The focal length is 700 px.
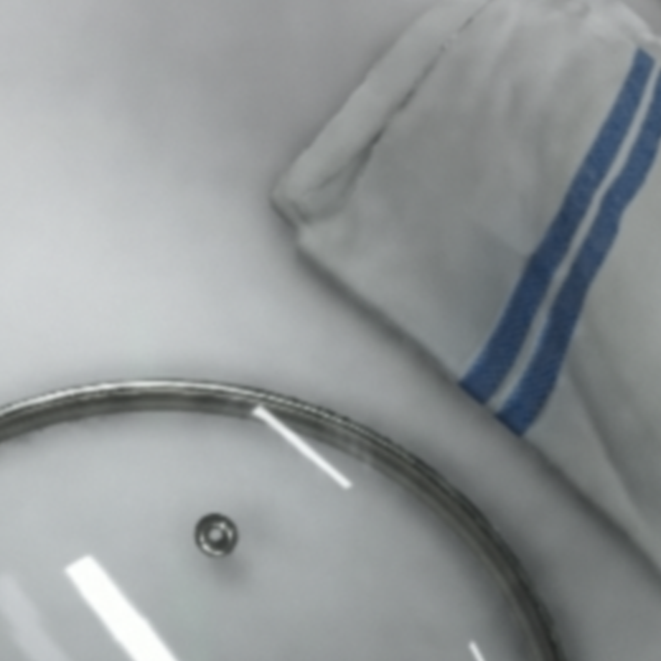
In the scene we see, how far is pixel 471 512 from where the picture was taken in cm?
18.2

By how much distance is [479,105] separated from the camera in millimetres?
236

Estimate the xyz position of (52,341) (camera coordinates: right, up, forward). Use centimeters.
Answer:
(-7.8, -0.2, 18.6)

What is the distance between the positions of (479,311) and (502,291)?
0.038 feet

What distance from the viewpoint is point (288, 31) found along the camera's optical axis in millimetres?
242

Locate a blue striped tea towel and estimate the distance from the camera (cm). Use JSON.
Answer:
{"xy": [494, 171], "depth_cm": 22.8}

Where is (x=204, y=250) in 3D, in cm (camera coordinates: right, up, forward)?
(-3.7, 2.4, 20.5)

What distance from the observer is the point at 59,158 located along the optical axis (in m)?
0.206

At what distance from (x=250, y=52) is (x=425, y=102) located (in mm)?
63

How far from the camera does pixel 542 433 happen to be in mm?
203

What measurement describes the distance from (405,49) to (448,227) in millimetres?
77

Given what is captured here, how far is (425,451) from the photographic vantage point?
0.200m

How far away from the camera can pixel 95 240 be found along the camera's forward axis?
0.653ft

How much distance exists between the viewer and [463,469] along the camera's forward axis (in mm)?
201

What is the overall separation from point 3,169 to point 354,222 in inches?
4.32
